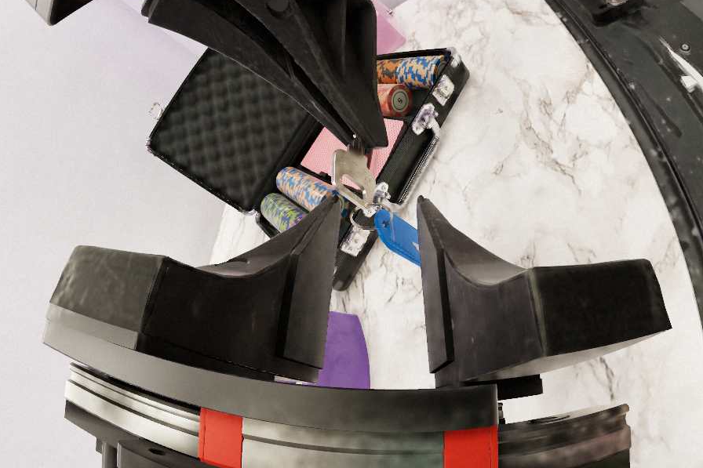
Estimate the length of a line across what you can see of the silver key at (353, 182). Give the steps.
True span ~ 2.7 cm
Endpoints: (342, 148), (362, 209)
Span in pixels = sqrt((362 - 342)**2 + (209 - 148)**2) = 64 px
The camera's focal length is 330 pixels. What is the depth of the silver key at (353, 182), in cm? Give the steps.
Distance = focal length * true span / span in pixels = 330 * 2.7 / 64 = 13.9 cm
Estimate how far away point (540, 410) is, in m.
0.172
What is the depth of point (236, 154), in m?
0.454
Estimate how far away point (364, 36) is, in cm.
15.9
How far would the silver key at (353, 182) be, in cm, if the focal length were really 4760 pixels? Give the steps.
Distance = focal length * true span / span in pixels = 4760 * 2.7 / 64 = 200.8 cm
